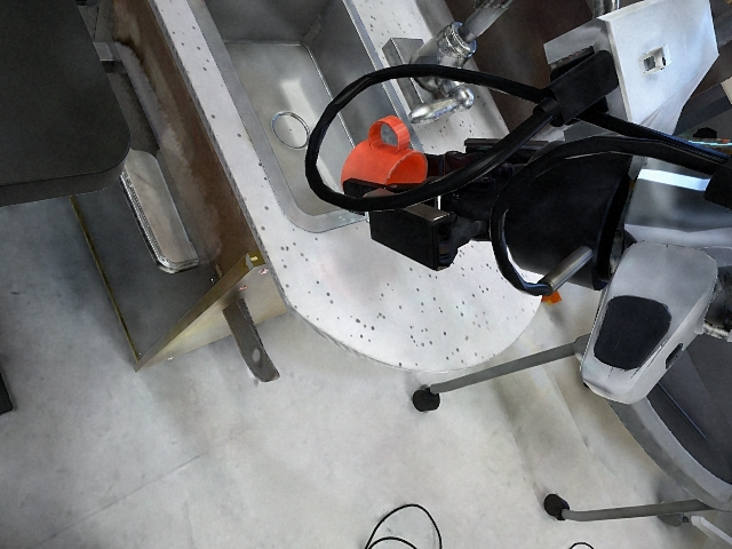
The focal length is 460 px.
Question: Judging from the image, how far is the faucet located at (469,30) from the spot at pixel (565,70)?
1. 31.4 centimetres 2. 16.6 centimetres 3. 59.2 centimetres
Answer: 1

Question: how far away is the faucet located at (469,30) from the camera in this shot
1. 187.6 centimetres 2. 89.7 centimetres 3. 42.9 centimetres
Answer: 3

Question: How far from the red cup located at (410,168) is the chair located at (722,536)?
1. 239.5 centimetres 2. 119.6 centimetres 3. 169.2 centimetres
Answer: 3

Question: What distance is the spot at pixel (392,47) from the camera at?
1. 199.8 centimetres 2. 97.7 centimetres 3. 47.8 centimetres
Answer: 3

Question: Is the red cup located at (410,168) in front of the tap lever located at (459,90), as seen from the camera?
1. No 2. Yes
Answer: 2

Question: Taking depth into account, what's the distance between the spot at pixel (60,34) and the tap lever located at (459,90)?
1. 18.5 centimetres 2. 9.3 centimetres 3. 36.9 centimetres
Answer: 3

